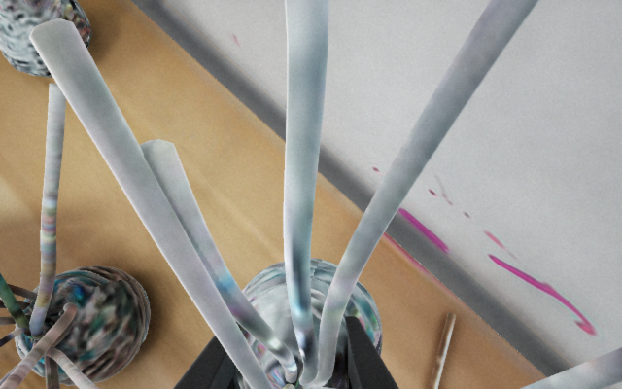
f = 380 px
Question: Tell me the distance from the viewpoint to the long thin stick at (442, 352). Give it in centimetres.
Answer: 23.8 centimetres.

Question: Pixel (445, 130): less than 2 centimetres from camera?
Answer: No.

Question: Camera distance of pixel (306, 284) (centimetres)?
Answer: 4.7 centimetres.

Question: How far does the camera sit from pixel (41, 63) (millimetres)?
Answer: 270 millimetres.

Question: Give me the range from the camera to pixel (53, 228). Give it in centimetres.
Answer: 17.0 centimetres.

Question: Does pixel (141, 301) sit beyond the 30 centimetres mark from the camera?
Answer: No.

